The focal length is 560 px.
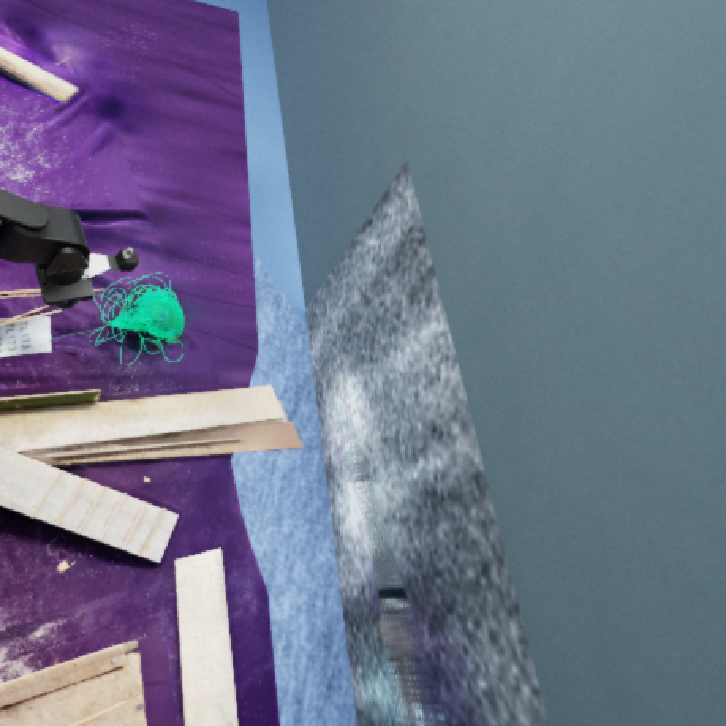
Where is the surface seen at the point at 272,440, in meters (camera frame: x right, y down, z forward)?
(-0.165, 0.135, 1.025)

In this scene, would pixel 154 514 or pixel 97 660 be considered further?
pixel 154 514

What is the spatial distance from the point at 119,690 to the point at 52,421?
384mm

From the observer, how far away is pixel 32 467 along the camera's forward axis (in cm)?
83.4

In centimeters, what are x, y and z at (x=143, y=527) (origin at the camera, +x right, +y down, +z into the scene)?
(-33.8, 24.7, 88.0)

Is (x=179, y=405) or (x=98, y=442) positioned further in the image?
(x=179, y=405)

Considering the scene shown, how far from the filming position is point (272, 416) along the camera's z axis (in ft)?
3.396

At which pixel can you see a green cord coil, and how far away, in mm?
[160, 315], 1003 mm

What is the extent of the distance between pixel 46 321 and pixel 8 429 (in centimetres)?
19.7

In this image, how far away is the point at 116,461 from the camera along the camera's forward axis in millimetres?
903

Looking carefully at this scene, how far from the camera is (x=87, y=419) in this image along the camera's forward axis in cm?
89.7

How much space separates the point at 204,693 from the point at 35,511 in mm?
351

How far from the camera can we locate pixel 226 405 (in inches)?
39.55

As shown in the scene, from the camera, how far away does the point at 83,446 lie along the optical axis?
2.911ft

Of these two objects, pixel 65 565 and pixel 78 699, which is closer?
pixel 78 699

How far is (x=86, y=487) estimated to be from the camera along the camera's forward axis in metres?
0.859

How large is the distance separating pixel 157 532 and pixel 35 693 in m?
0.236

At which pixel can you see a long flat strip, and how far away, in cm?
(214, 445), 97.7 cm

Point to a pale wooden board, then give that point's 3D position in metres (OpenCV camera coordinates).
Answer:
(125, 529), at (-0.359, 0.246, 0.869)

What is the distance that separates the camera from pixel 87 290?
81.8 centimetres
